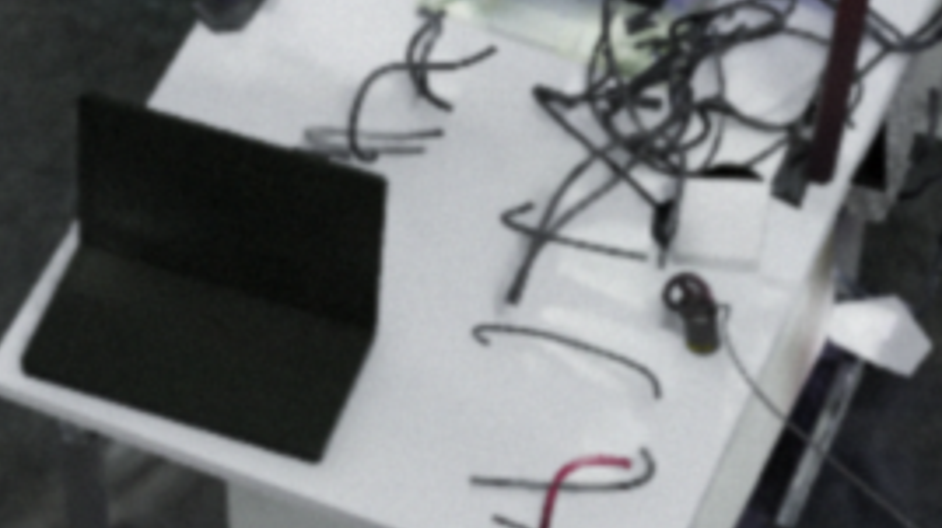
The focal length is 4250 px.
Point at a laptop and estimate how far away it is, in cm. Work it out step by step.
Pixel: (222, 222)
Edge pixels: (77, 241), (378, 328)
Size in the image = √((378 − 77)² + (328 − 241)²) = 313 px
Actual size ≈ 27.3 cm
Depth = focal length × actual size ÷ size in the image = 4250 × 27.3 ÷ 313 = 370.7 cm
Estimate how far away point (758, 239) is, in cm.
363.5
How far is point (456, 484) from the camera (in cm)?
350.2
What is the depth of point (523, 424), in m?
3.541
